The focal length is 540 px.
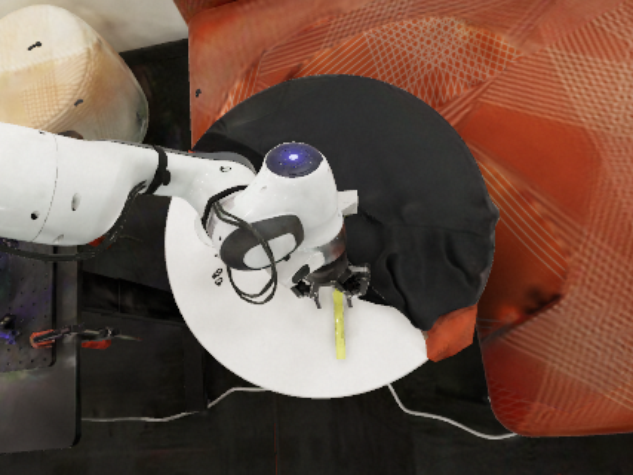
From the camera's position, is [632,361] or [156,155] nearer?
[156,155]

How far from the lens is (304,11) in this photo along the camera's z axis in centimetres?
140.1

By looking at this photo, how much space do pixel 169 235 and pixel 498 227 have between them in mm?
699

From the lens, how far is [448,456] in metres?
1.50

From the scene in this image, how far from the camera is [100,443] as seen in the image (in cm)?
170.0

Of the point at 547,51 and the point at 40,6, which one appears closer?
the point at 547,51

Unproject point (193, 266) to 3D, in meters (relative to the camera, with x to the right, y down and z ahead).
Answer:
(-0.236, 0.055, 1.015)

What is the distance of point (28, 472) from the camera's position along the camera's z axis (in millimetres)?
1725

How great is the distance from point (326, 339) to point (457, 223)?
29.8 cm

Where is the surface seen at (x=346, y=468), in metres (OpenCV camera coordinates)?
(0.085, 0.661, 1.541)

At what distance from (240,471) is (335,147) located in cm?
108.5

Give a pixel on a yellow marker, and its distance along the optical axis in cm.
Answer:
(341, 354), 90.7 cm

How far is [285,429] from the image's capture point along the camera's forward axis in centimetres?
159.7

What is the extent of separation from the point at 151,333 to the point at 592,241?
4.300 feet

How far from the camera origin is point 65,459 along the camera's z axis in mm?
1710

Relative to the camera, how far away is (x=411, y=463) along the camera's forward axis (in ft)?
4.96

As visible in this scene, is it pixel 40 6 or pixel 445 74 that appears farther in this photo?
pixel 40 6

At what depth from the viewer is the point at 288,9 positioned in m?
1.41
